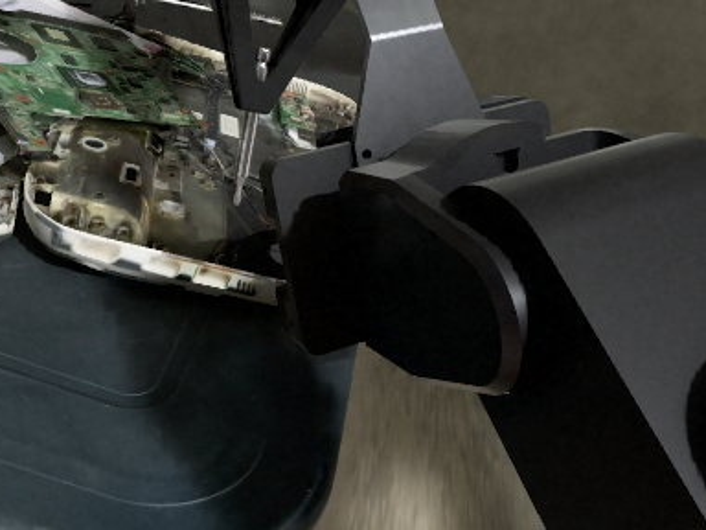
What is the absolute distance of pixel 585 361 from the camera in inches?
6.64

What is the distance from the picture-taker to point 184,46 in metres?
0.60

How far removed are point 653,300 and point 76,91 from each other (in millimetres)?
367

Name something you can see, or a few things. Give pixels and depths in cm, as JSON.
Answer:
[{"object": "green motherboard", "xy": [76, 87], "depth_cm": 45.2}]

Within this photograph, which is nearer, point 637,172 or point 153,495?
point 637,172

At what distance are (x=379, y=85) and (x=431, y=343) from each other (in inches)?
3.51

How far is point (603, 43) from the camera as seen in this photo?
2122 mm

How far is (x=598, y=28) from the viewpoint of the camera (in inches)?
82.91

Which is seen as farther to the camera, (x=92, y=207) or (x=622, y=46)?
(x=622, y=46)

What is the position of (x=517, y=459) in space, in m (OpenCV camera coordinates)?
(0.040, 0.047, 0.205)

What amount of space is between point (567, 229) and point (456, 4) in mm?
2055

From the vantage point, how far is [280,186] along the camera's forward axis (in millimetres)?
254

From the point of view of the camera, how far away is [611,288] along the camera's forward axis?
0.17 metres

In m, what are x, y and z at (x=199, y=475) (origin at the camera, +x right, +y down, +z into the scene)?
(-0.058, 0.080, 0.313)

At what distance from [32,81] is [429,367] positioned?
31.5 centimetres

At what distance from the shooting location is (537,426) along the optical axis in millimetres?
192

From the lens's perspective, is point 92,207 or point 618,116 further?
point 618,116

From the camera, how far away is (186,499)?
301 mm
